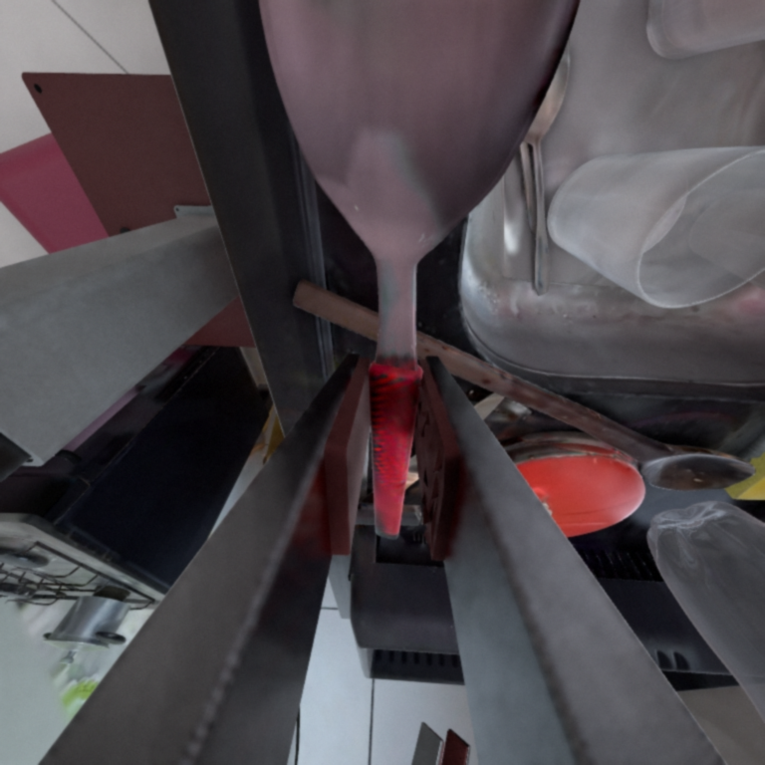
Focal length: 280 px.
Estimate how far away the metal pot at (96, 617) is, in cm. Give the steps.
True size ~ 12.6 cm
Opposite edges: (77, 598), (96, 650)
Size in pixels = sqrt((96 - 77)**2 + (650 - 598)**2) = 55 px
Depth = focal length * true size / size in pixels = 280 * 12.6 / 55 = 64.1 cm
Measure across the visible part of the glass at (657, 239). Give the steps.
True size ~ 8.6 cm
Opposite edges: (654, 152), (660, 306)
Size in pixels = sqrt((660 - 654)**2 + (306 - 152)**2) = 154 px
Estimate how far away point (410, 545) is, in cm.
35.3
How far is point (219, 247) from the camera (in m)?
0.540
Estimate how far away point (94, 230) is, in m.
0.952
